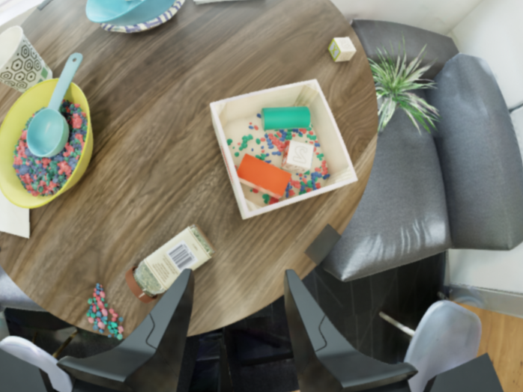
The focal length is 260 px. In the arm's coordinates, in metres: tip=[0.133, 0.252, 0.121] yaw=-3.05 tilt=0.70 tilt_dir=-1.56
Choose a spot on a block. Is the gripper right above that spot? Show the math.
Block: pixel (300, 152)
Going straight down, the gripper lands at: (233, 247)
Error right in the picture ≈ 0.078 m
Error up in the picture ≈ 0.111 m
Picture right, in the arm's axes = (cos(yaw), sin(yaw)) = (cos(-3.05), sin(-3.05)) = (-0.996, -0.091)
Picture up, in the arm's axes = (-sin(yaw), cos(yaw)) = (0.091, -0.996)
Move = error right · picture right + error up · picture up = 0.078 · (-0.996, -0.091) + 0.111 · (0.091, -0.996) = (-0.068, -0.118) m
New position = tip + move = (0.133, 0.252) + (-0.068, -0.118) = (0.065, 0.134) m
Distance to move = √((-0.068)² + (-0.118)²) = 0.136 m
Lined up (within 0.02 m)? 0.136 ≥ 0.02, so no
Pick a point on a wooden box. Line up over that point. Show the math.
Wooden box: pixel (228, 112)
Going straight down, the gripper lands at: (233, 247)
Error right in the picture ≈ -0.008 m
Error up in the picture ≈ 0.161 m
Picture right, in the arm's axes = (cos(yaw), sin(yaw)) = (cos(-3.05), sin(-3.05)) = (-0.996, -0.091)
Picture up, in the arm's axes = (-sin(yaw), cos(yaw)) = (0.091, -0.996)
Move = error right · picture right + error up · picture up = -0.008 · (-0.996, -0.091) + 0.161 · (0.091, -0.996) = (0.023, -0.160) m
New position = tip + move = (0.133, 0.252) + (0.023, -0.160) = (0.156, 0.092) m
Distance to move = √(0.023² + (-0.160)²) = 0.162 m
Lined up already (within 0.02 m)? 0.162 ≥ 0.02, so no
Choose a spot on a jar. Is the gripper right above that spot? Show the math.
Jar: pixel (169, 266)
Going straight down, the gripper lands at: (233, 247)
Error right in the picture ≈ -0.071 m
Error up in the picture ≈ -0.019 m
Picture right, in the arm's axes = (cos(yaw), sin(yaw)) = (cos(-3.05), sin(-3.05)) = (-0.996, -0.091)
Picture up, in the arm's axes = (-sin(yaw), cos(yaw)) = (0.091, -0.996)
Move = error right · picture right + error up · picture up = -0.071 · (-0.996, -0.091) + (-0.019) · (0.091, -0.996) = (0.069, 0.025) m
New position = tip + move = (0.133, 0.252) + (0.069, 0.025) = (0.202, 0.277) m
Distance to move = √(0.069² + 0.025²) = 0.073 m
Lined up (within 0.02 m)? 0.073 ≥ 0.02, so no
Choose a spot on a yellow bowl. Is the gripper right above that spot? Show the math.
Yellow bowl: pixel (34, 98)
Going straight down, the gripper lands at: (233, 247)
Error right in the picture ≈ -0.294 m
Error up in the picture ≈ 0.197 m
Picture right, in the arm's axes = (cos(yaw), sin(yaw)) = (cos(-3.05), sin(-3.05)) = (-0.996, -0.091)
Picture up, in the arm's axes = (-sin(yaw), cos(yaw)) = (0.091, -0.996)
Move = error right · picture right + error up · picture up = -0.294 · (-0.996, -0.091) + 0.197 · (0.091, -0.996) = (0.311, -0.169) m
New position = tip + move = (0.133, 0.252) + (0.311, -0.169) = (0.444, 0.083) m
Distance to move = √(0.311² + (-0.169)²) = 0.354 m
Lined up (within 0.02 m)? 0.354 ≥ 0.02, so no
